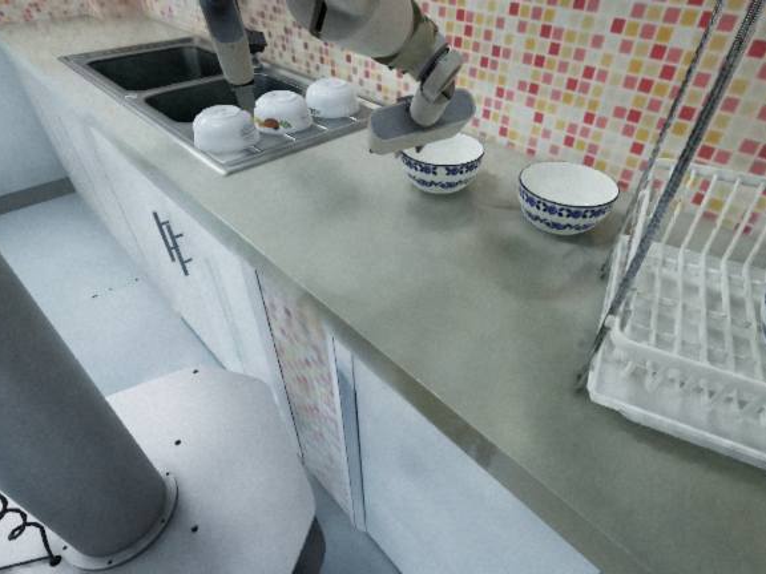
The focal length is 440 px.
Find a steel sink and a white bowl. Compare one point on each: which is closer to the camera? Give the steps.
Steel sink: at (158, 77), depth ≈ 163.6 cm
White bowl: at (290, 116), depth ≈ 100.7 cm
Depths: 100.7 < 163.6
Answer: white bowl
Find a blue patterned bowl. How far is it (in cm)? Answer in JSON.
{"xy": [543, 199], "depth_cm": 65.0}
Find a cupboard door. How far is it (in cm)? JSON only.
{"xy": [224, 267], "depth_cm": 91.2}
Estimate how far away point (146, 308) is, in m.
1.713
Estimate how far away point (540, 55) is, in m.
0.818
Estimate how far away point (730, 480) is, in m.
0.402
